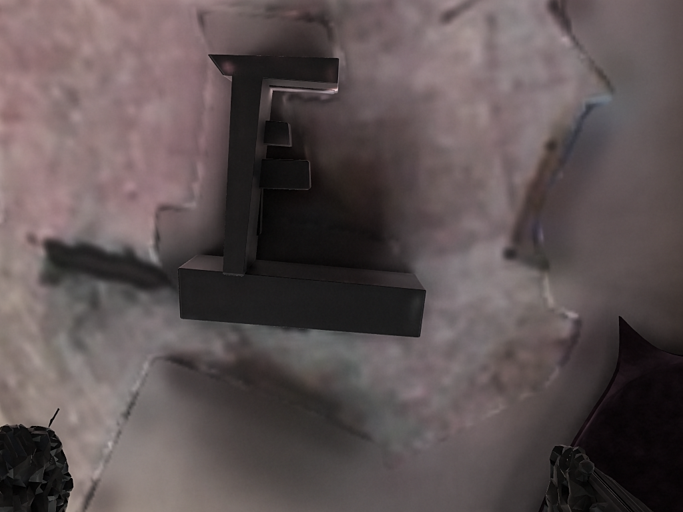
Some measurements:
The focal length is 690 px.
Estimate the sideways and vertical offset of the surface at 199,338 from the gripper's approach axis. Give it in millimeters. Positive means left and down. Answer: (26, 12)
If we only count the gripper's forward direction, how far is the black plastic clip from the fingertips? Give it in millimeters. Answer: 37
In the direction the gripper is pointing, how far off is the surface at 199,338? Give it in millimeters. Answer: 50
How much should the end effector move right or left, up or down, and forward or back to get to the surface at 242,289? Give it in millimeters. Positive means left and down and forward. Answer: (13, -7, 38)
